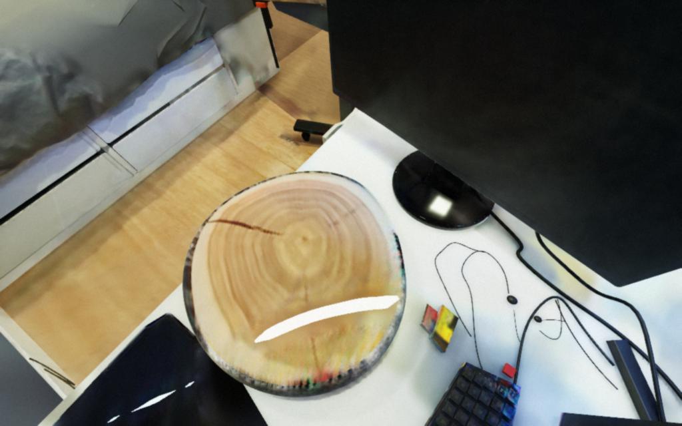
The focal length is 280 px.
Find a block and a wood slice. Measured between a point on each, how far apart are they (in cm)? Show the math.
Block: pixel (429, 327), depth ≈ 43.0 cm
Wood slice: pixel (336, 281), depth ≈ 42.1 cm
Gap in the image plane ≈ 16.1 cm
Depth gap = 43.0 − 42.1 = 0.9 cm
Distance = √(gap in the image plane² + depth gap²) = √(16.1² + 0.9²) = 16.1 cm
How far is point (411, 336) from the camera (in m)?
0.444
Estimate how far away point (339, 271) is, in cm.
42.9
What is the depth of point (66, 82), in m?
1.108
